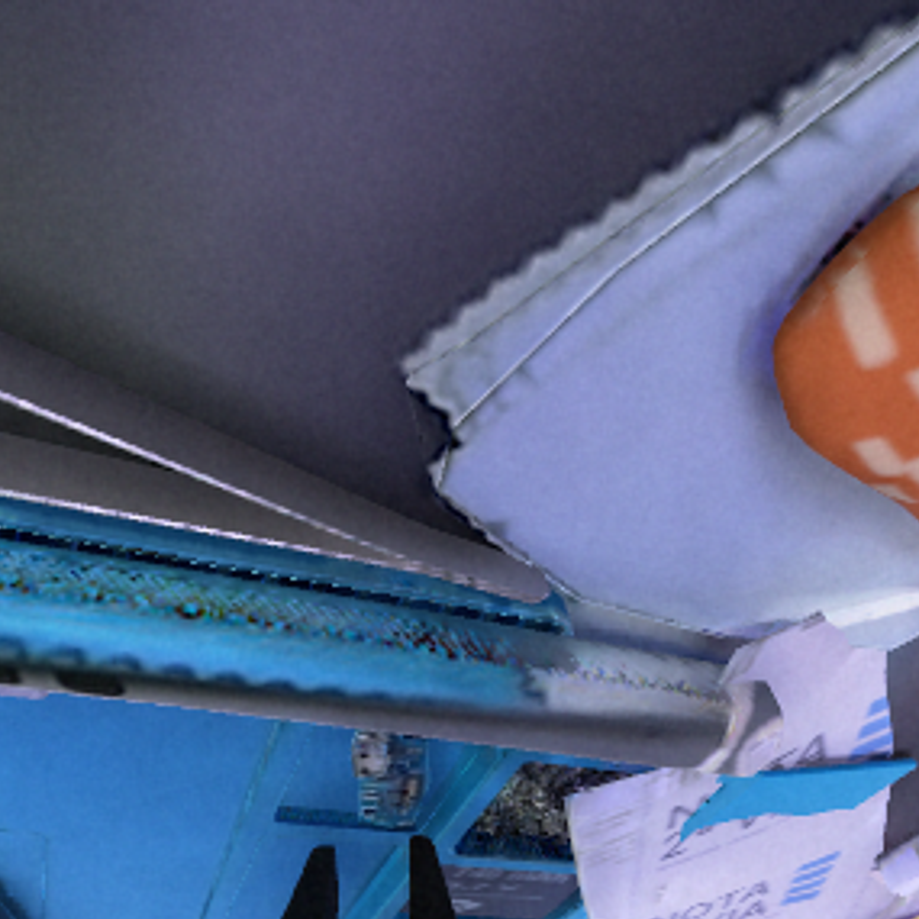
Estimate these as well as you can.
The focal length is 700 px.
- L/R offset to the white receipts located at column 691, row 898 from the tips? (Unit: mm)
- About 73 mm right, I think.
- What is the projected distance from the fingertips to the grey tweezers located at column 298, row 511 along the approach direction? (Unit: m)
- 0.005 m forward.
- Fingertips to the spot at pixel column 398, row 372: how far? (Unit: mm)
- Close to 78 mm.
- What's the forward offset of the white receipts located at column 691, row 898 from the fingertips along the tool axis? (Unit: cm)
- 2.6 cm ahead.
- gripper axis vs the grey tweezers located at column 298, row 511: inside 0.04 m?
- no
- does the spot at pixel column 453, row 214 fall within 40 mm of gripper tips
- no
